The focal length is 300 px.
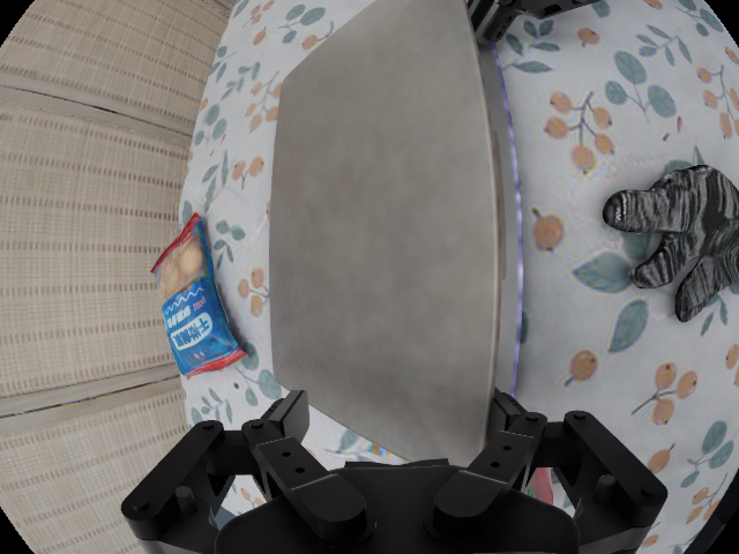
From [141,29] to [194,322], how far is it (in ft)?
2.169

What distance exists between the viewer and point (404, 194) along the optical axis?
0.462 feet

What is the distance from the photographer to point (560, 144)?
17.2cm

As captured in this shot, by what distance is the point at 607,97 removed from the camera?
5.91 inches

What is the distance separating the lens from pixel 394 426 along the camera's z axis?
14.9cm

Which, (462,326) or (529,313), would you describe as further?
(529,313)

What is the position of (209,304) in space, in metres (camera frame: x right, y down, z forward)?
(-0.176, 0.030, 0.297)

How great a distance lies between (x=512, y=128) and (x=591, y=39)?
0.441 feet

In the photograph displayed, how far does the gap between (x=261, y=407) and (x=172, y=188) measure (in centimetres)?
46.1

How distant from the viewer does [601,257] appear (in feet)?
0.542

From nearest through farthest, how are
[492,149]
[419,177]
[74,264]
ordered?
[492,149], [419,177], [74,264]

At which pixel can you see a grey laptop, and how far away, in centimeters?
(371, 126), 15.7 centimeters

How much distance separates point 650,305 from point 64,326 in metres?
0.681

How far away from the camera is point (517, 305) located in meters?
0.185

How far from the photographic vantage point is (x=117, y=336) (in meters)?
0.370

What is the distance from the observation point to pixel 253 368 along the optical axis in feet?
0.981

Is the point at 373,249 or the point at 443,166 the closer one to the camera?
the point at 443,166

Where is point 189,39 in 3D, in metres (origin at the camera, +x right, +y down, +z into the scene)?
(-0.440, -0.581, 0.476)
